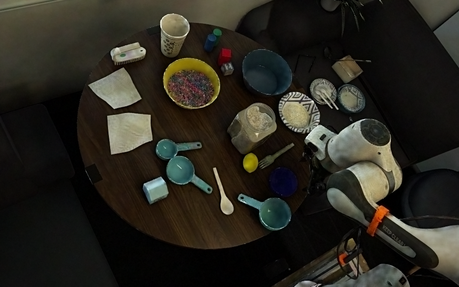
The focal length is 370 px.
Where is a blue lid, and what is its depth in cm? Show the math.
Position in the image: (279, 182)
Opposite edges: (271, 171), (293, 193)
Size in pixels = sqrt((293 - 271)^2 + (193 - 171)^2) = 31 px
Actual size: about 9.3 cm
Depth = focal length * actual size / size in pixels = 370 * 9.3 / 31 = 111.0 cm
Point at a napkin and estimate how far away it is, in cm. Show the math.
Position in the image: (108, 87)
Opposite edges: (102, 98), (133, 82)
Size in pixels = sqrt((133 - 102)^2 + (98 - 82)^2) = 35 px
Actual size: about 10.5 cm
Depth = focal length * actual size / size in pixels = 370 * 10.5 / 35 = 111.0 cm
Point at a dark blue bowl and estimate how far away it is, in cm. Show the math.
Position in the image: (273, 69)
Opposite edges: (261, 49), (271, 95)
Size in pixels = sqrt((271 - 261)^2 + (95 - 49)^2) = 47 px
Actual size: about 16.0 cm
Depth = focal length * actual size / size in pixels = 370 * 16.0 / 47 = 126.0 cm
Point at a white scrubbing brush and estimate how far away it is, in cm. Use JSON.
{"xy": [135, 54], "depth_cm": 114.6}
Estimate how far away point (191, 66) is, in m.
1.17
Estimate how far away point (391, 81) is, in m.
2.14
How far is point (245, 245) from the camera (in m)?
2.13
